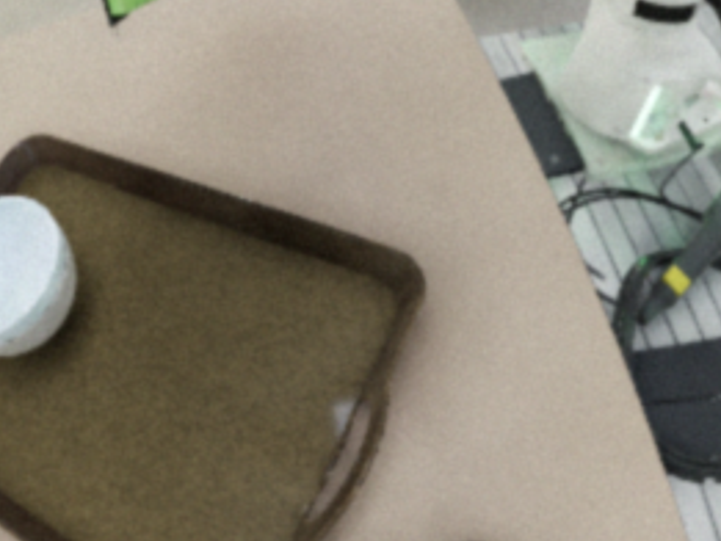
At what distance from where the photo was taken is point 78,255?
18.77 inches

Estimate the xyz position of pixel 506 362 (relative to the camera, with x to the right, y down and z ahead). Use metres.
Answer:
(0.096, 0.061, 0.413)

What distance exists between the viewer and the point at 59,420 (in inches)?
16.11

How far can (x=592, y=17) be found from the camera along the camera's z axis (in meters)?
0.599

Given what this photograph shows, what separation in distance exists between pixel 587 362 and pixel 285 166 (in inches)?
10.81

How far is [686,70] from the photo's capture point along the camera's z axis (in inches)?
23.42

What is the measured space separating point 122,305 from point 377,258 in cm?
19.0

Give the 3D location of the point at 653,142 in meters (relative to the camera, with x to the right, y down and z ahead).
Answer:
(0.323, -0.141, 0.648)

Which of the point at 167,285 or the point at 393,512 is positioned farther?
the point at 167,285

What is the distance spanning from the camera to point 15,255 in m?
0.445

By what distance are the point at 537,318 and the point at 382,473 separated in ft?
0.485

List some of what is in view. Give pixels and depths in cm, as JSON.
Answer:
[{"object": "black slab", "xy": [708, 368], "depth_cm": 54.1}]

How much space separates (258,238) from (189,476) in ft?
0.588

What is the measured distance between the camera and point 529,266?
0.447m

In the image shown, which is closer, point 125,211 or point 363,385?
point 363,385

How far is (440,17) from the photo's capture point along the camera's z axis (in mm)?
588

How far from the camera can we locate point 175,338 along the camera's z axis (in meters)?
0.436

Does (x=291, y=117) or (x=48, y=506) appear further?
(x=291, y=117)
